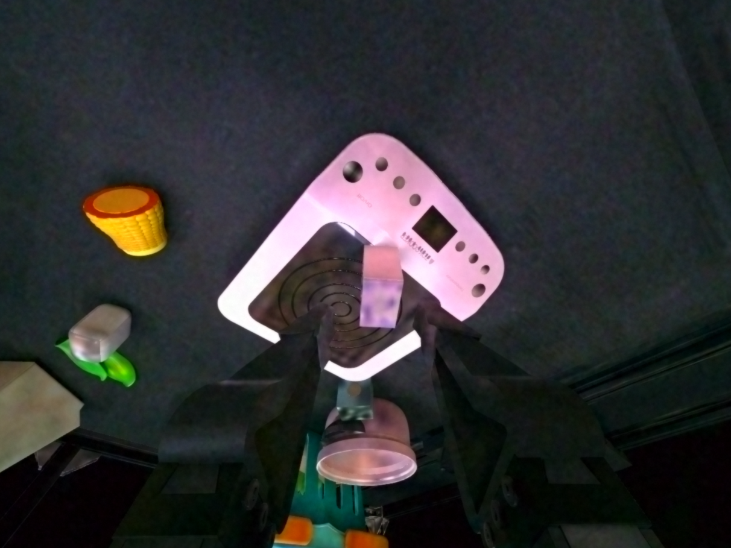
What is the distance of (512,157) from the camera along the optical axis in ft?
0.561

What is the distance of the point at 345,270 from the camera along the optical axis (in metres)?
0.183

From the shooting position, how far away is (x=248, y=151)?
6.73 inches

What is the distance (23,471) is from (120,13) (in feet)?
1.835

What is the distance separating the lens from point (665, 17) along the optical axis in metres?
0.129

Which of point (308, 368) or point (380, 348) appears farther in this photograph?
point (380, 348)

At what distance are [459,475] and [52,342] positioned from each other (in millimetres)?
412

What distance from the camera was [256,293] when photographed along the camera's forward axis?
197 mm

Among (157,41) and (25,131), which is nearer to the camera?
(157,41)

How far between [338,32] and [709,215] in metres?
0.288

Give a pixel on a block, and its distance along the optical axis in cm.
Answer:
[373, 310], 15.3 cm

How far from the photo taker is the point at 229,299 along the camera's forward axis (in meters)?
0.201

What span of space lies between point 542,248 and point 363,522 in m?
0.414

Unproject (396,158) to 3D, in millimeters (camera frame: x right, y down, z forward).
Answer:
(18, -66, 150)

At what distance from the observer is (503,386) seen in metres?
0.064

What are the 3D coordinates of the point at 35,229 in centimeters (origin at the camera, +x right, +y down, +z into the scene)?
(-25.4, -3.4, 20.6)

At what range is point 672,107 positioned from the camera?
0.153 meters

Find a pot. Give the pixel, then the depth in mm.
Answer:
(372,455), 374 mm

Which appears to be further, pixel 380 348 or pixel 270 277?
pixel 380 348
